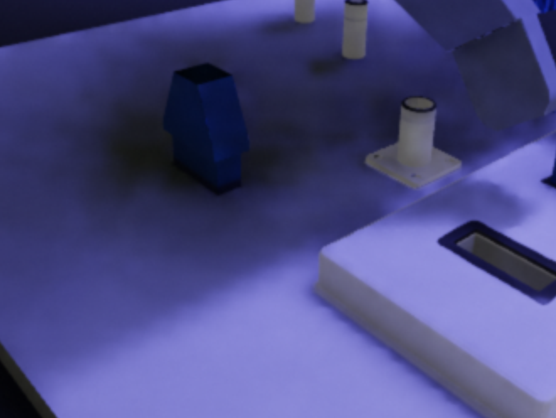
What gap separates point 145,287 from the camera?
14.7 cm

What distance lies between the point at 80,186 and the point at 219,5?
0.14 m

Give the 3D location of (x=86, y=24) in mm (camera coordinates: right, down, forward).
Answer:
(-73, -71, 293)

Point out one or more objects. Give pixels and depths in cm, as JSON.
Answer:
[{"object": "small blue block", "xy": [211, 120], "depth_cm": 16.5}]

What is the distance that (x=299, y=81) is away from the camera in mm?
231

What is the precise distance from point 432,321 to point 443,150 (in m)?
0.08

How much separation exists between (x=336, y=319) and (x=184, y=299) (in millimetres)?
28

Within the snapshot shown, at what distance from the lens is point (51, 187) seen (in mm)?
178

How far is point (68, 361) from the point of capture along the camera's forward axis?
13.1 centimetres

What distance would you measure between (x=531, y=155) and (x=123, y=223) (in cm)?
9.3

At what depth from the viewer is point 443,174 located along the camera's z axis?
0.595ft

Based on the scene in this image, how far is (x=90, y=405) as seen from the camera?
12.3 centimetres

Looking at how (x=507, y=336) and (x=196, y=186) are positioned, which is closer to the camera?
(x=507, y=336)

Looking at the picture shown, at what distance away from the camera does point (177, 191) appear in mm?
176

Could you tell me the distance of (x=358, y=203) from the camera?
172 mm

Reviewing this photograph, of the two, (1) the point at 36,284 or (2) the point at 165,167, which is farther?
(2) the point at 165,167

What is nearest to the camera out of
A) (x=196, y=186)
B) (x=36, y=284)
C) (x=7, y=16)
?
(x=36, y=284)

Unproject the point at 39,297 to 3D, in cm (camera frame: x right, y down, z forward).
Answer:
(-4.3, 1.6, 14.5)
